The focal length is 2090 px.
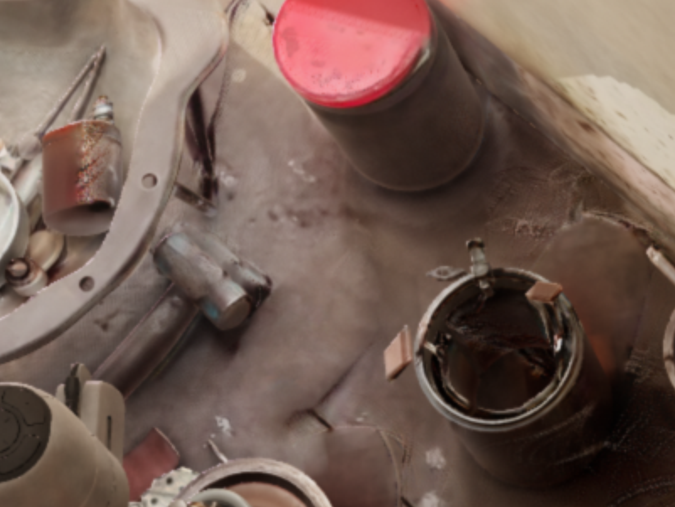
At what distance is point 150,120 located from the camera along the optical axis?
62.60 inches

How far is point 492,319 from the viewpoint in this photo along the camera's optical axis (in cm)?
154.4

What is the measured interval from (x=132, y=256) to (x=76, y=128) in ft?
0.487

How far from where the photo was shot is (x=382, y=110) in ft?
5.067

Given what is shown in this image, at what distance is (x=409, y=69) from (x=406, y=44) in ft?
0.073

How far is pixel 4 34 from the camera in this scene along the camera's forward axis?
1718mm

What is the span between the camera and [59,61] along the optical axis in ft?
5.649

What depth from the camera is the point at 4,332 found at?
154.6 centimetres

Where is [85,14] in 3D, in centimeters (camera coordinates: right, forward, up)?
(-20.4, 169.8, 19.4)

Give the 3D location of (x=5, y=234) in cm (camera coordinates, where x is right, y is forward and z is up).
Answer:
(-26.4, 168.1, 1.5)

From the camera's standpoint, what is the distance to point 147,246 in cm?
155.4

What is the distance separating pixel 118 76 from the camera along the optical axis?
1.702m
